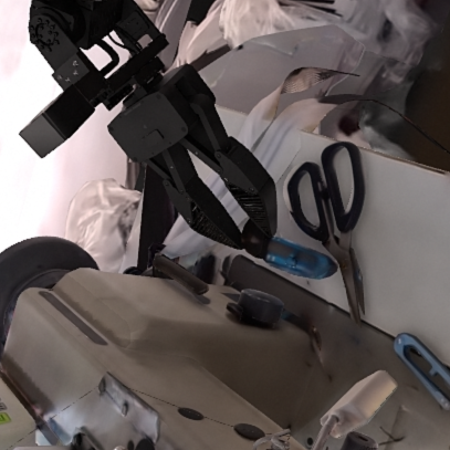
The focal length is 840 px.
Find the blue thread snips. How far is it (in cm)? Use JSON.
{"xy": [400, 348], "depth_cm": 66.2}
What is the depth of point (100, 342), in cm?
65.0
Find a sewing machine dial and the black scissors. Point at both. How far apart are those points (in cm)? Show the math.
Sewing machine dial: at (262, 309), depth ≈ 72.3 cm
Black scissors: at (351, 274), depth ≈ 71.8 cm
Difference across the image ≈ 8.1 cm
Depth difference = 72.3 - 71.8 = 0.5 cm
Distance = √(difference across the image² + depth difference²) = √(8.1² + 0.5²) = 8.1 cm
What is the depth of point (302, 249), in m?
0.721
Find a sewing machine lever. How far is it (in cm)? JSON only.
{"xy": [185, 276], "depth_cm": 77.0}
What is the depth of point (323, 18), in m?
1.016
